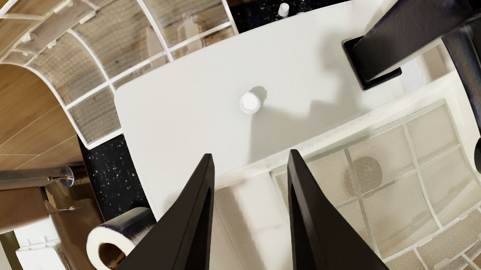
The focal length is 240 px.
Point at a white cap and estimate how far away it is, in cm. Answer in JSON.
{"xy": [251, 105], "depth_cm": 16.2}
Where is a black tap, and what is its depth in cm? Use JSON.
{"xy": [422, 13], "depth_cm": 9.4}
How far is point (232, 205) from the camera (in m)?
0.269
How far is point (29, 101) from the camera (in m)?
0.297
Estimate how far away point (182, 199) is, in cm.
8.1
